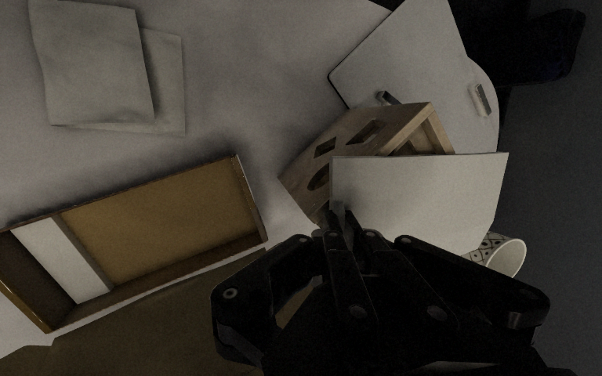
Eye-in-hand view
Can you tell how far the white napkin at column 100, row 46 is from the camera? Round it.
approximately 20 cm

Range to the cardboard box at column 131, row 249? Round it.
approximately 27 cm

Quick one: how much further out is the surface at column 377, row 70 than the surface at column 323, row 342? Round it.
approximately 23 cm

